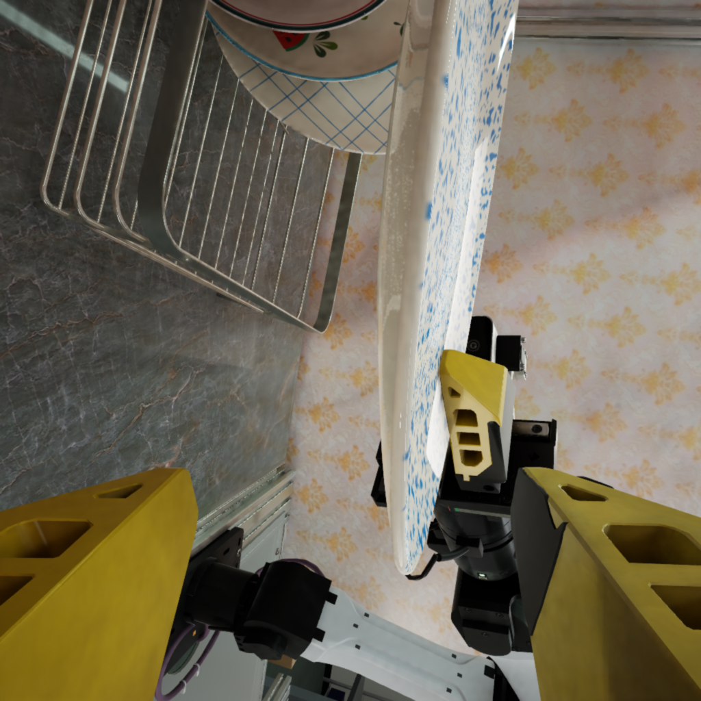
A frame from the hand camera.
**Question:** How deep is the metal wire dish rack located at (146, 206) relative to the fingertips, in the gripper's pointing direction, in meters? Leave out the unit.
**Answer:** 0.181

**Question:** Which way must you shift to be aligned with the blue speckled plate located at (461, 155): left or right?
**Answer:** right

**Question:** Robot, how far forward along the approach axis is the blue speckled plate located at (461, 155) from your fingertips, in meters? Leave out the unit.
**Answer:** 0.121

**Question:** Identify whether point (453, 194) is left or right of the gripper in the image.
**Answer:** right

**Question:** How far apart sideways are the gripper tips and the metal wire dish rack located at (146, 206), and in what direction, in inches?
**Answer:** left: 4.0

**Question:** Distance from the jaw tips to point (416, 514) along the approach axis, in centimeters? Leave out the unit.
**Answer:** 5.5

